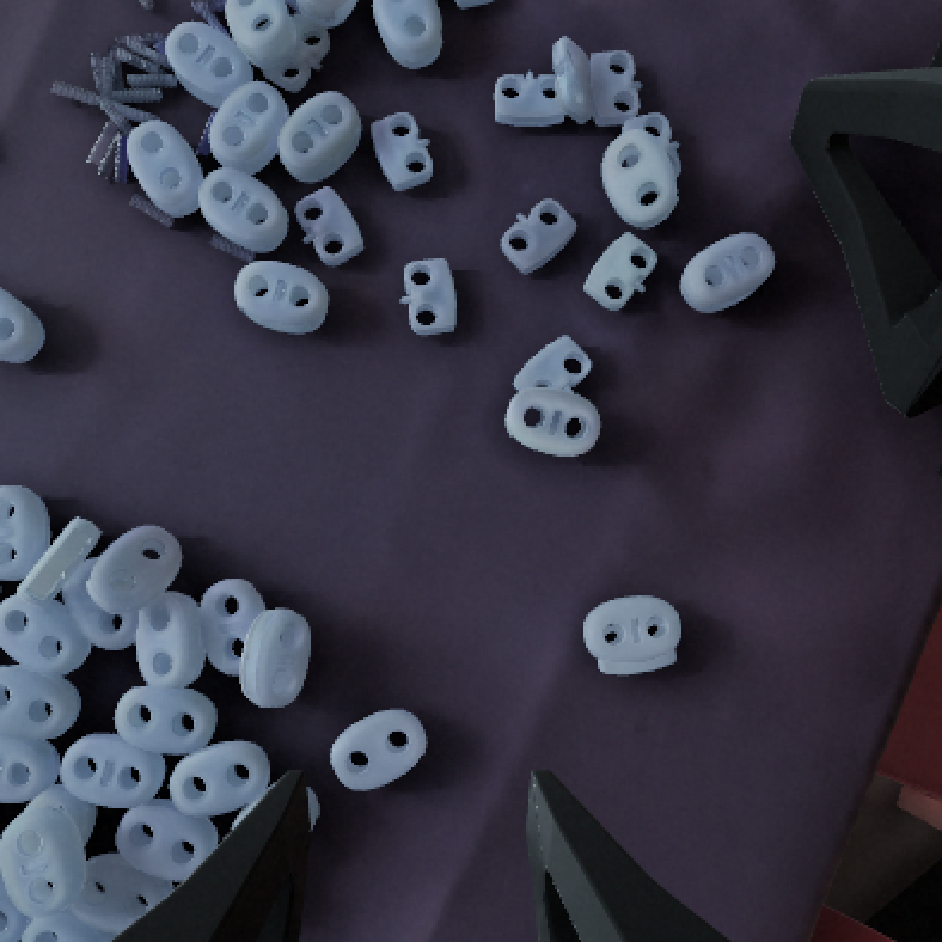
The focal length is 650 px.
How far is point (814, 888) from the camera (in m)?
0.16
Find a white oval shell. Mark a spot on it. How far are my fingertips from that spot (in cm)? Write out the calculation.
Where the fingertips would meet: at (418, 801), depth ≈ 10.8 cm
White oval shell: at (359, 735), depth ≈ 15.0 cm
Forward = object depth − fingertip depth = 15.0 − 10.8 = 4.2 cm
Right of the fingertips ≈ -1.4 cm
Down from the fingertips ≈ 0.1 cm
Straight-line distance = √(forward² + right² + down²) = √(4.2² + (-1.4)² + 0.1²) = 4.4 cm
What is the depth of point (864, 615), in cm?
16.1
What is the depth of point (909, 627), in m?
0.16
